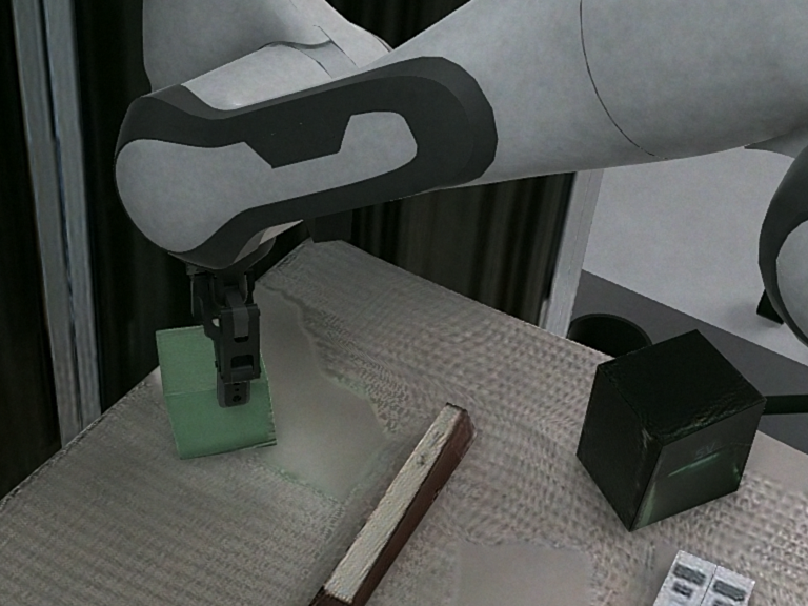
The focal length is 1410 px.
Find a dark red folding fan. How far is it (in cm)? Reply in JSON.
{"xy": [372, 549], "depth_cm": 97.5}
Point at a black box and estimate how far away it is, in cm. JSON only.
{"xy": [644, 413], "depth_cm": 99.3}
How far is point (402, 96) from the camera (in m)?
0.631
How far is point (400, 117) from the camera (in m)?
0.637
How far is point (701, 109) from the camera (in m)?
0.583
